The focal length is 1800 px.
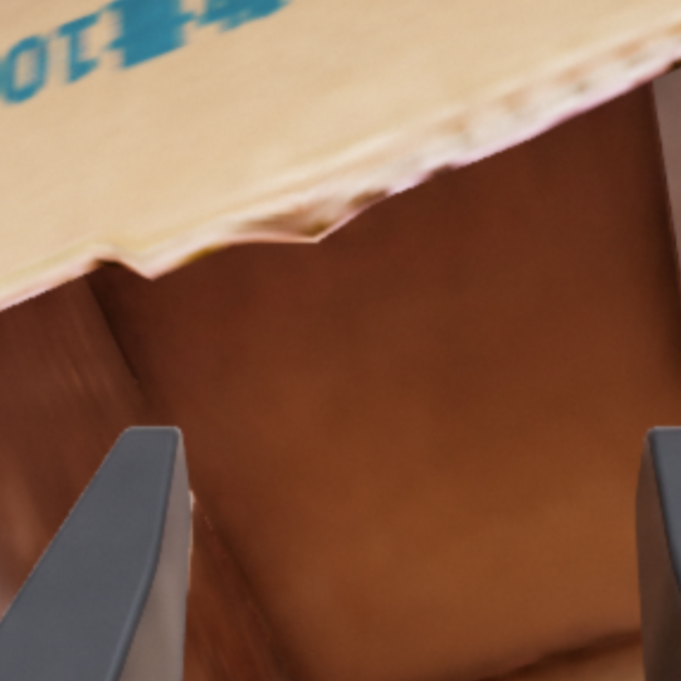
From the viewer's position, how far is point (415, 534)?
0.381 m

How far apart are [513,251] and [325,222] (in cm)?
16.5

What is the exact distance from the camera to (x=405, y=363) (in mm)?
354

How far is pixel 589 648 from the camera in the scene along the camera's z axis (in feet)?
1.335

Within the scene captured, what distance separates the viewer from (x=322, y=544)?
38.0cm

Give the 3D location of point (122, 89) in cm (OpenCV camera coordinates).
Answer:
(-2.6, -3.0, 21.7)

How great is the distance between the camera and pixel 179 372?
1.153 feet

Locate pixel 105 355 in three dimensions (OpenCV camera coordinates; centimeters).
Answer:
(-4.4, 0.3, 33.7)

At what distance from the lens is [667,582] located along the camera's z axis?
12.2 cm

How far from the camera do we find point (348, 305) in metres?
0.344

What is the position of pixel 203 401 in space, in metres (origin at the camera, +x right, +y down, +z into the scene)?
(-0.027, 0.012, 0.356)

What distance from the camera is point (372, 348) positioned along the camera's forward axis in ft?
1.150

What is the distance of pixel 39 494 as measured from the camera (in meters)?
0.284
